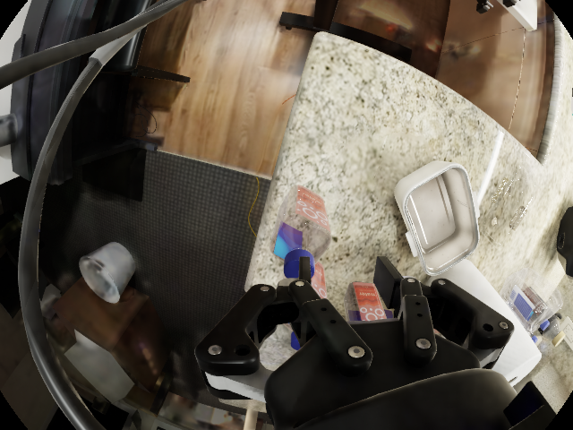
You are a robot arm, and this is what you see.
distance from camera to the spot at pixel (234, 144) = 48 inches
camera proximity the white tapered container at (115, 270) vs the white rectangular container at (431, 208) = The white rectangular container
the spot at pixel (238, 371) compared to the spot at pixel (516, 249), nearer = The spot at pixel (238, 371)
